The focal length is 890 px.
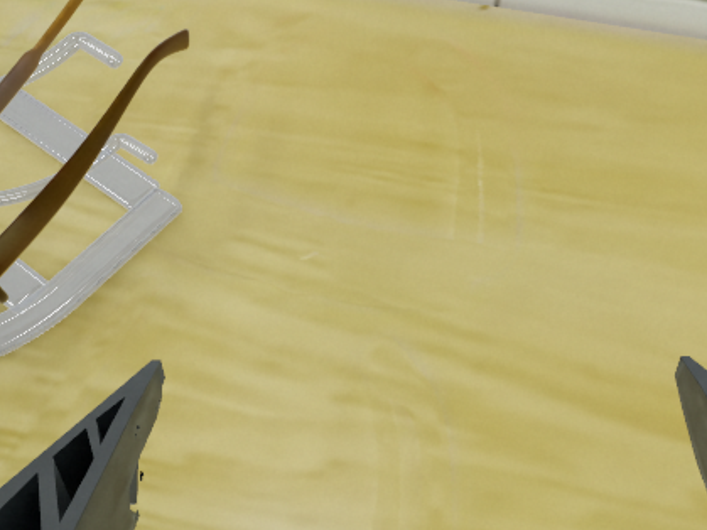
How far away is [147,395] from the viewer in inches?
5.36

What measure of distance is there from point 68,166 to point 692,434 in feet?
0.873

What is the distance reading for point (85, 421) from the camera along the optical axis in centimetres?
12.9

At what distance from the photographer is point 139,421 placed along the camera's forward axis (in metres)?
0.133

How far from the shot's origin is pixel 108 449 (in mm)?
123

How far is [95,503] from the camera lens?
0.384 ft

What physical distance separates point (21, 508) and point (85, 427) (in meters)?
0.014

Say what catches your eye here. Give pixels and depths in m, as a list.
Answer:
- clear plastic display rack (34,318): 0.371 m
- brown plastic frame glasses (10,240): 0.326 m

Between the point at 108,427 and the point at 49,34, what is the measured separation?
0.211 meters

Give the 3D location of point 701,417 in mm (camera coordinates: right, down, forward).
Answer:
(53, 23, 132)

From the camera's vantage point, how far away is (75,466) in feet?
0.420

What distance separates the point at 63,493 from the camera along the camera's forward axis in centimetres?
12.3

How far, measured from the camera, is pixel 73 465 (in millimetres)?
128

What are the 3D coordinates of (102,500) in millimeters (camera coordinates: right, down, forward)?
(-33, 31, 119)
